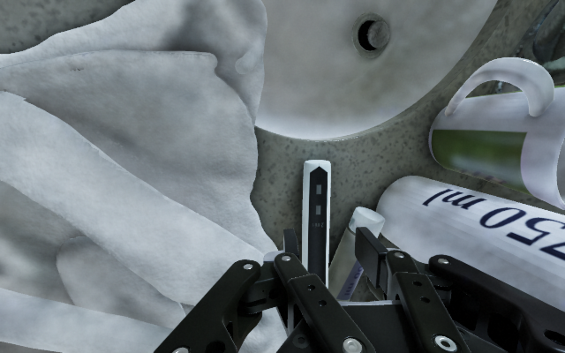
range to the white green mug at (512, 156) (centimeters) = 18
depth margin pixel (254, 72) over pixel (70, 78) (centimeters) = 4
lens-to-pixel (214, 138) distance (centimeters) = 18
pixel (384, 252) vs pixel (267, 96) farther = pixel (267, 96)
